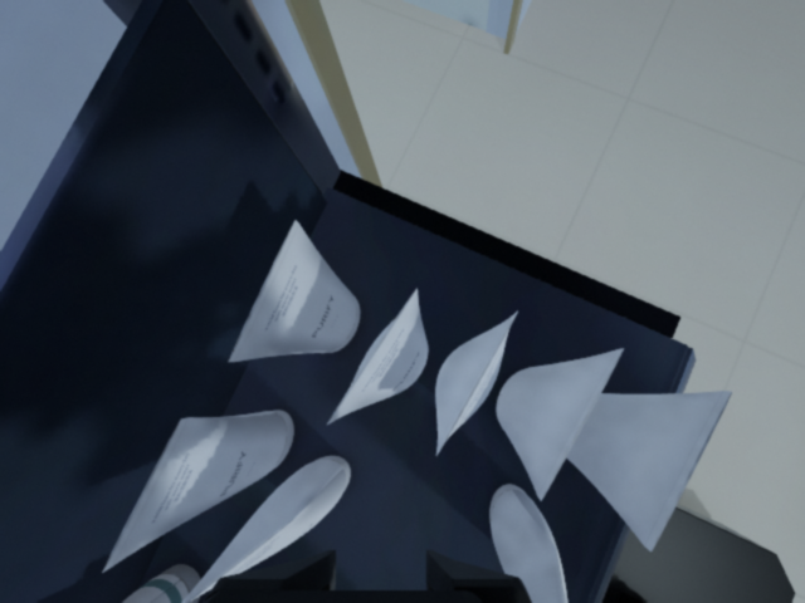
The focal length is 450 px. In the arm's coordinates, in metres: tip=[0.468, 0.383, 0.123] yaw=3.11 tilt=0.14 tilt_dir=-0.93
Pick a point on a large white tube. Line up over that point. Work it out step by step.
Large white tube: pixel (455, 396)
Where the gripper would land: (411, 470)
Offset right in the picture ≈ 0.033 m
Offset up in the picture ≈ 0.067 m
Picture right, in the arm's axes = (cos(yaw), sin(yaw)) = (cos(3.11), sin(3.11)) = (-1.000, 0.032)
Picture up, in the arm's axes = (-sin(yaw), cos(yaw)) = (-0.032, -1.000)
Move = offset right · picture right + offset up · picture up = 0.033 · (-1.000, 0.032) + 0.067 · (-0.032, -1.000) = (-0.035, -0.066) m
Goal = tip + move = (0.468, 0.383) + (-0.035, -0.066) = (0.433, 0.317) m
Distance to move = √((-0.035)² + (-0.066)²) = 0.075 m
Lined up before moving (within 0.02 m)? 0.075 ≥ 0.02, so no
